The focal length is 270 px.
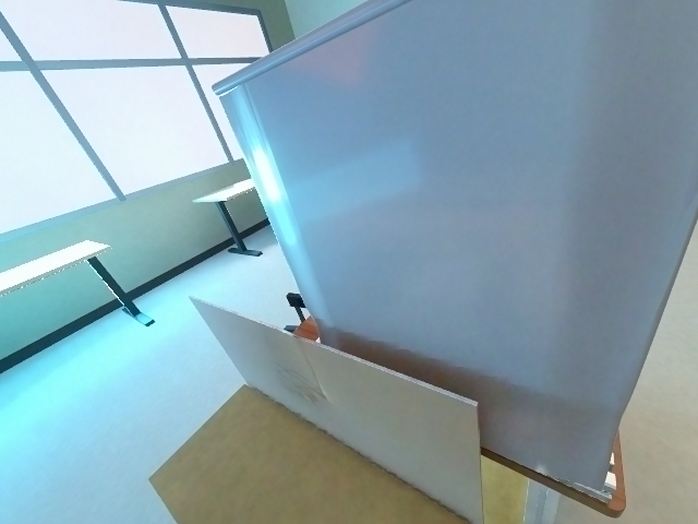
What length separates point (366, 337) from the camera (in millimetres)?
373

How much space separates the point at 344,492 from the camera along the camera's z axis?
49.1 cm

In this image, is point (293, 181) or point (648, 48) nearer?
point (648, 48)

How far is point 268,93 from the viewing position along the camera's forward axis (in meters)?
0.256

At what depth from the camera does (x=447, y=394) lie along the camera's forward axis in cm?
27.3

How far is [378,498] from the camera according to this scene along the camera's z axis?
0.469 m

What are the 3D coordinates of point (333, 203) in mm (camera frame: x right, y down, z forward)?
(-15, -60, 278)

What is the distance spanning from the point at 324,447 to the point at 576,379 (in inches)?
20.16

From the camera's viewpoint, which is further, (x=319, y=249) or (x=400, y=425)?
(x=400, y=425)

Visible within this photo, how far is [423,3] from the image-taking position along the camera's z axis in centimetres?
15.6

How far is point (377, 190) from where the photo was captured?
23.8 centimetres

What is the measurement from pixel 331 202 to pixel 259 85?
0.124 m

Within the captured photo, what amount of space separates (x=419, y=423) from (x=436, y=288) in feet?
0.644

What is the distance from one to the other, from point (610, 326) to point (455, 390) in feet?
0.592

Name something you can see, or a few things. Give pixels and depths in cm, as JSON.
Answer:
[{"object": "thin rectangular sheet", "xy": [437, 440], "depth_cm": 33.5}]

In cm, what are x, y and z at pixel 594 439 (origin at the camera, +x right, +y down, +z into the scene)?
(23.6, 16.9, 24.5)

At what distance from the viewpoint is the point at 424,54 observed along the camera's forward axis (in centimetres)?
16.8

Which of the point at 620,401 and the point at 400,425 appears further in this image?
the point at 400,425
